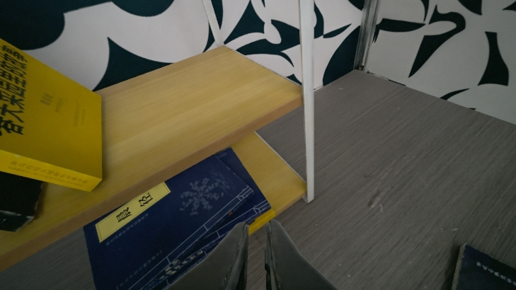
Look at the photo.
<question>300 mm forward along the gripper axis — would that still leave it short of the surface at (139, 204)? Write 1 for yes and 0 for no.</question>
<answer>0</answer>
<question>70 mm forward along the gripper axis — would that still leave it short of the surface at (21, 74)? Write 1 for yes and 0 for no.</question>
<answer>1</answer>
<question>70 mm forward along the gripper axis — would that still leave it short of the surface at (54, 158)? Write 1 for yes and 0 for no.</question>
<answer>0</answer>
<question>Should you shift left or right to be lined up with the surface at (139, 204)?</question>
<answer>left</answer>
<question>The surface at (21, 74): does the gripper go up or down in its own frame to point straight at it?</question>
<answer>up</answer>
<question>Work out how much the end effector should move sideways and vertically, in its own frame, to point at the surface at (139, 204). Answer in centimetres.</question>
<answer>left 16.4, down 9.3</answer>
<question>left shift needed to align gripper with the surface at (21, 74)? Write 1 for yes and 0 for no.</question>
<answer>1</answer>
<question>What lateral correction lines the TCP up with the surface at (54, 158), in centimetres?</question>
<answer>left 12.4</answer>
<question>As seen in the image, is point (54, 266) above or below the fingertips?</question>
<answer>below</answer>
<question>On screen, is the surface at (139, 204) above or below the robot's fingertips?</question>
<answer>above</answer>
